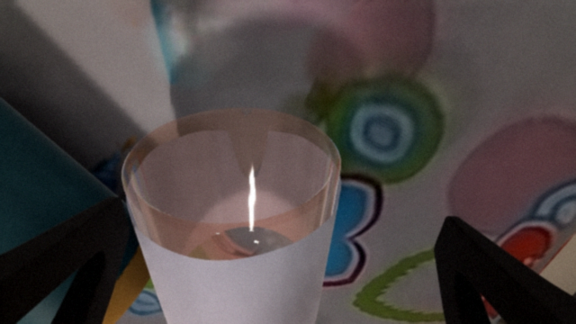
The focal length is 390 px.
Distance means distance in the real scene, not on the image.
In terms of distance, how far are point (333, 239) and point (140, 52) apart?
0.403 feet

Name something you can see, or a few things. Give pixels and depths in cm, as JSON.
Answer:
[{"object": "white cup", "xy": [273, 196], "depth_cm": 17.2}]

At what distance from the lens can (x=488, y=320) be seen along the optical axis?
9.5 cm

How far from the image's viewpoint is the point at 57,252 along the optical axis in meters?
0.080

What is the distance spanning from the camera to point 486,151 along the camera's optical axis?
165 millimetres

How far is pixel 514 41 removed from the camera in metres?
0.139

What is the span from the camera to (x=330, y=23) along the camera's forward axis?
0.449 feet

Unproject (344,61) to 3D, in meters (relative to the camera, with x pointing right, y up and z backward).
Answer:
(0.021, 0.037, -0.144)

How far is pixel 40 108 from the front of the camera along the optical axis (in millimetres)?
158

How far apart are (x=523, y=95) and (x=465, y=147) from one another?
29 millimetres

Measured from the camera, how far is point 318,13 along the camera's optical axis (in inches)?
5.31

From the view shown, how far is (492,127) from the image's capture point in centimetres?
15.8

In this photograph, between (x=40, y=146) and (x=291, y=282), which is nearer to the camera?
(x=291, y=282)

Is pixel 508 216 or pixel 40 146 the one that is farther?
pixel 508 216

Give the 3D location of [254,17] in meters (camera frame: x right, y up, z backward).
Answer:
(-0.012, 0.051, -0.136)

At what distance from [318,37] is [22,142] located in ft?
0.358

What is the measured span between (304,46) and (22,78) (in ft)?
0.361

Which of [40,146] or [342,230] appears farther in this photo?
[342,230]
